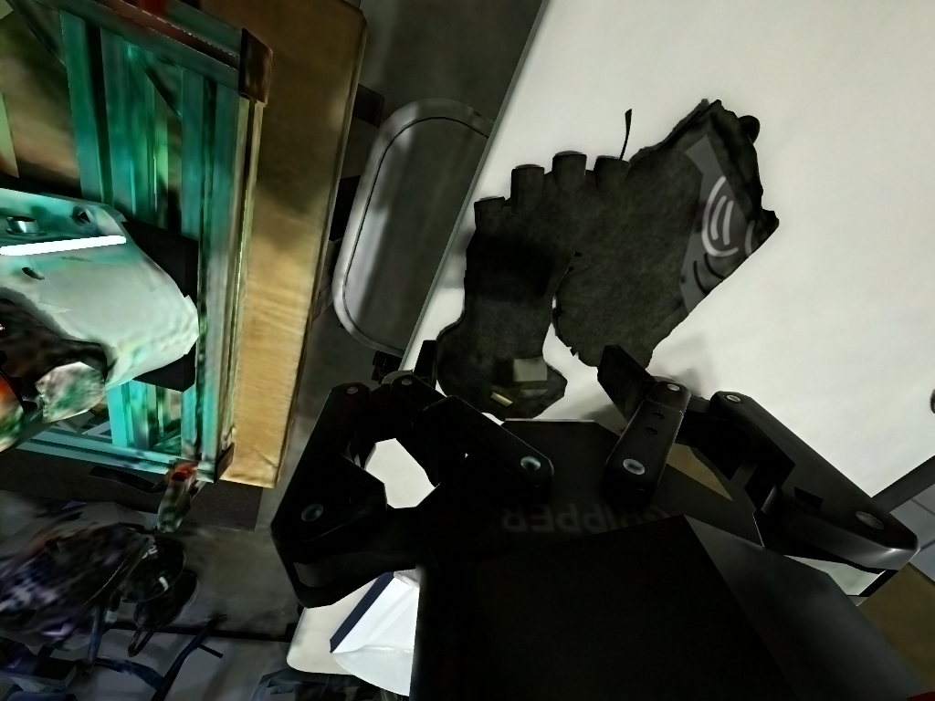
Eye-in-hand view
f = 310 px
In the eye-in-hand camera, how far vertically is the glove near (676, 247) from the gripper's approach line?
4.4 cm up.
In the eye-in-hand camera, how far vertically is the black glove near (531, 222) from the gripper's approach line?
6.1 cm up.
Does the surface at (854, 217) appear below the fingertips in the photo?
No.
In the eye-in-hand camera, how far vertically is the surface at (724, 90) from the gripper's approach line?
13.1 cm up.
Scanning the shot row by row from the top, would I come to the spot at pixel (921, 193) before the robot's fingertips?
Yes.
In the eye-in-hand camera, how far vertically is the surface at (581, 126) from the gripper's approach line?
11.3 cm up.
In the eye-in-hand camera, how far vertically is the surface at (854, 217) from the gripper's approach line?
6.2 cm up.
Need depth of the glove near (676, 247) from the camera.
20.9 cm.
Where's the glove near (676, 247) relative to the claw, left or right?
Right.
